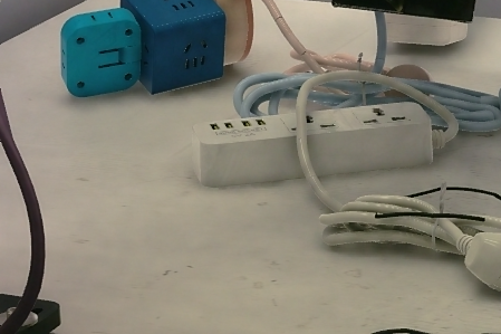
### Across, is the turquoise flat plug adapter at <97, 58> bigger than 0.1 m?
no

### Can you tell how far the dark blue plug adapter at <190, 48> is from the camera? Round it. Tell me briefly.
Somewhere near 2.0 m.

